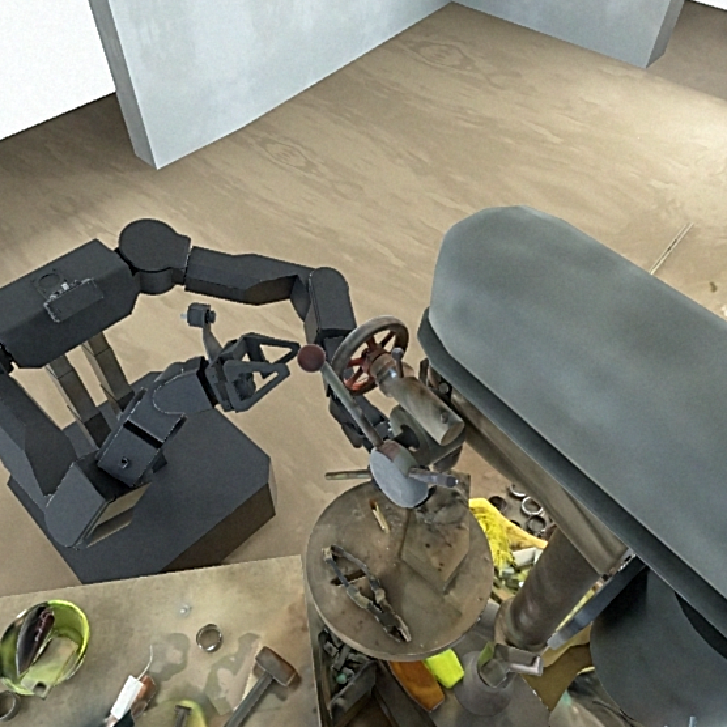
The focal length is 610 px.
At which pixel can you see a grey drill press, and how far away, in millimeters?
(658, 409), 541 millimeters

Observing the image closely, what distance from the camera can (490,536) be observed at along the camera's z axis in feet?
5.076

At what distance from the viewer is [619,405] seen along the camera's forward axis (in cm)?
55.5

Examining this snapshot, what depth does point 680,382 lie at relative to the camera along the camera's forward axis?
55.5cm

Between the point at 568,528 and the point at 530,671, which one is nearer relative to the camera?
the point at 568,528

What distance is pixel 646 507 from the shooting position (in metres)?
0.572

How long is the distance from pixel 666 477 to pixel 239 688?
1.065 meters

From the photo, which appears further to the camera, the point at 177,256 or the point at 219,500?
the point at 219,500

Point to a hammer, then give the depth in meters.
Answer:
(273, 662), 1.249 meters

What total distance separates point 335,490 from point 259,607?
68.7 cm

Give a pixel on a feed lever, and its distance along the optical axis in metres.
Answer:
(409, 487), 0.792 metres

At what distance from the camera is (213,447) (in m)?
1.830

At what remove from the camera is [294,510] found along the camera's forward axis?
1971 mm

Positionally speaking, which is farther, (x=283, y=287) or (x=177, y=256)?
(x=283, y=287)

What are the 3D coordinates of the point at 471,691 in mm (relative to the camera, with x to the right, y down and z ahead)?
(257, 782, 1417)

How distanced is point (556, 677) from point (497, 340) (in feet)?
4.467

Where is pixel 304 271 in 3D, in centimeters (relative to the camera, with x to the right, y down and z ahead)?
(-12.8, -19.4, 132.1)

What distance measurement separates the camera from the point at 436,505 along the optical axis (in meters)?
1.182

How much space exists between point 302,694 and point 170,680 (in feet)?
0.940

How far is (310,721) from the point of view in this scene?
1.210 metres
